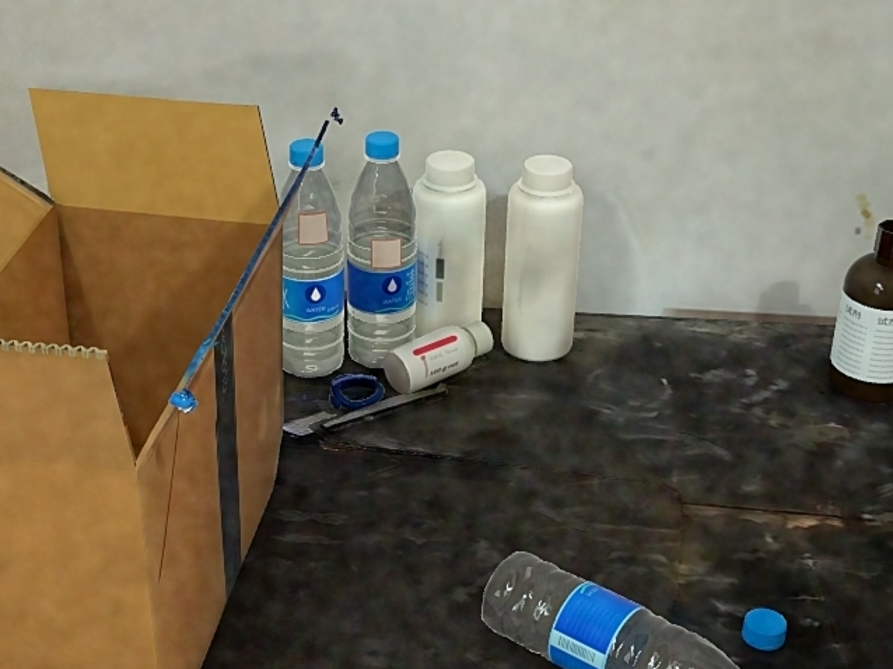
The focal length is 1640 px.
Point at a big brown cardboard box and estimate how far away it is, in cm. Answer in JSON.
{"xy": [147, 347], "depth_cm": 137.4}
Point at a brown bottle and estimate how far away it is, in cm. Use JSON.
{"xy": [871, 301], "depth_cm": 141.1}
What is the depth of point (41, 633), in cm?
109.0
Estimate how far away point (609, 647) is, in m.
1.12
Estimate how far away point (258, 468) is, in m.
1.31
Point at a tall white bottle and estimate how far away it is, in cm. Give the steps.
Position in the image: (528, 332)
Opposite edges: (534, 360), (549, 155)
Size in the image = sqrt((549 - 534)^2 + (360 - 155)^2) = 206 px
True size ≈ 19.3 cm
Distance = focal length * true size / size in the image = 1640 * 19.3 / 206 = 153.7 cm
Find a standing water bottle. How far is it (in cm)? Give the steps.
Position in the image: (378, 230)
Opposite edges: (347, 249), (416, 249)
Size in the image = 416 - 347 = 69 px
True size ≈ 6.3 cm
Distance = focal length * true size / size in the image = 1640 * 6.3 / 69 = 149.7 cm
